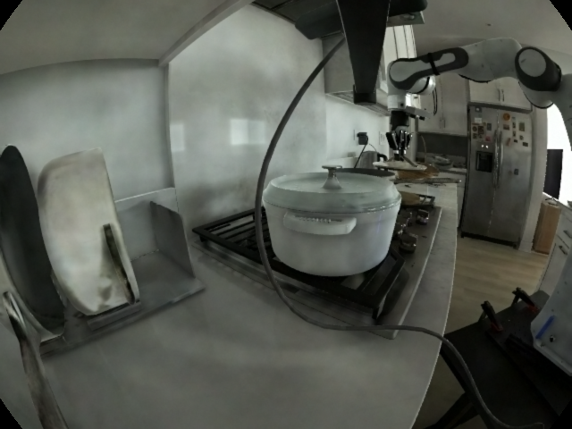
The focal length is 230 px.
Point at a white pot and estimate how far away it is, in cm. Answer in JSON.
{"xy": [333, 241], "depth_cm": 30.9}
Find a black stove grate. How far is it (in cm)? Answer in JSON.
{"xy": [360, 298], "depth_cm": 28.9}
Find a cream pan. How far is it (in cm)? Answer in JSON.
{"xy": [63, 217], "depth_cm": 18.3}
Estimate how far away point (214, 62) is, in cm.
56.4
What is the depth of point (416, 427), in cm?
65.4
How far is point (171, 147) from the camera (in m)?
0.534
